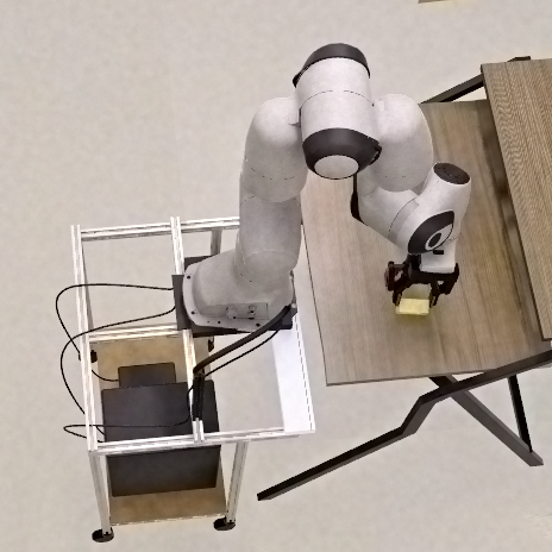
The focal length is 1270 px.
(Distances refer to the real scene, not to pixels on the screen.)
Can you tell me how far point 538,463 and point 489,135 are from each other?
2.950 feet

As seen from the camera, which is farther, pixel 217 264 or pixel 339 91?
pixel 217 264

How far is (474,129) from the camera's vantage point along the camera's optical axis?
282.2cm

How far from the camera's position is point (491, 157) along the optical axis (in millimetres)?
2792

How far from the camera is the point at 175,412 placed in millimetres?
2737

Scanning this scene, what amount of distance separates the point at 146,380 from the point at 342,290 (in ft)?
2.146

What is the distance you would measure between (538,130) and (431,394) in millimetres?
582

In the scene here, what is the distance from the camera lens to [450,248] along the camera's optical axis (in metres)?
2.405

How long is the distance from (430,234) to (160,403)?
0.773 metres

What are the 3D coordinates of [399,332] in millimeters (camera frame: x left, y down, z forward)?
(-248, 115, 2590)

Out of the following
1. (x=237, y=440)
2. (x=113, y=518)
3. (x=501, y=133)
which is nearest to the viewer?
(x=237, y=440)

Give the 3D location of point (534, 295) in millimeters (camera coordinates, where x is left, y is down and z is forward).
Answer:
(-499, 40, 2500)

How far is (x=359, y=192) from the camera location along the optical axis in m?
2.311

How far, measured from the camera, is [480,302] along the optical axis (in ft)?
8.643

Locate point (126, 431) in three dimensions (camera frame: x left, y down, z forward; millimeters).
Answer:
(321, 334, 2709)

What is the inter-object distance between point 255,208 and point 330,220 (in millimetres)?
477

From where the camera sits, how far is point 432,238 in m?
2.308

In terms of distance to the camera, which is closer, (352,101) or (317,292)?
(352,101)

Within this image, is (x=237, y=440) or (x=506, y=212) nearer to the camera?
(x=237, y=440)

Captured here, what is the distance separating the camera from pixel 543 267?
8.300ft

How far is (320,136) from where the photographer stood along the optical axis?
6.386 feet

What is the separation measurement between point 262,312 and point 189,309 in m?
0.148

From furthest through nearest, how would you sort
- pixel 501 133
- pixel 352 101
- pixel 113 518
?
pixel 113 518, pixel 501 133, pixel 352 101
